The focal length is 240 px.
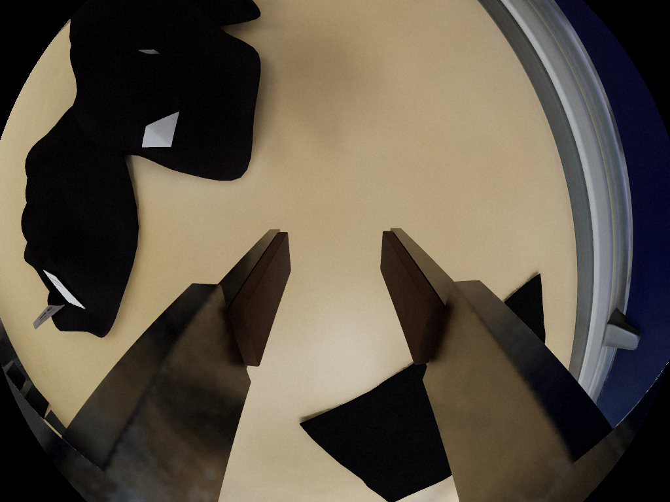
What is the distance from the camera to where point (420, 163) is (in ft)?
0.571

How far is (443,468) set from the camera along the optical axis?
0.800 feet

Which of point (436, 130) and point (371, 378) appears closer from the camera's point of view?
point (436, 130)

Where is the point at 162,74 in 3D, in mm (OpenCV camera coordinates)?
(-117, -120, 104)

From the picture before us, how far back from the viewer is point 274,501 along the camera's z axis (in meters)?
0.214

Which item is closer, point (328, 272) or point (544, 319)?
point (328, 272)

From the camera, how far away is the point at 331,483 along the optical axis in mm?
218

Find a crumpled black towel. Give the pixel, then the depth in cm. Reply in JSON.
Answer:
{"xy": [80, 188], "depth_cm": 10.9}

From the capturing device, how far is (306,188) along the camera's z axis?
0.540 feet

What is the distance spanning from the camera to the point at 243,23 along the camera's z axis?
13.3cm

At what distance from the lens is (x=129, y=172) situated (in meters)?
0.139

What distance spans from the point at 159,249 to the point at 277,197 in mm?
102

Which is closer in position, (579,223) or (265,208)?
(265,208)

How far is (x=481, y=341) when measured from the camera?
2.7 centimetres

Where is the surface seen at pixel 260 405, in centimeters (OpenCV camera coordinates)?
(-6.8, 14.1, 18.4)

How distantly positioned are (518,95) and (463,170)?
0.482 feet

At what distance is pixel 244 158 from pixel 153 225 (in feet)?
0.291

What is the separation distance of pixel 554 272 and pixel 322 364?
300 millimetres
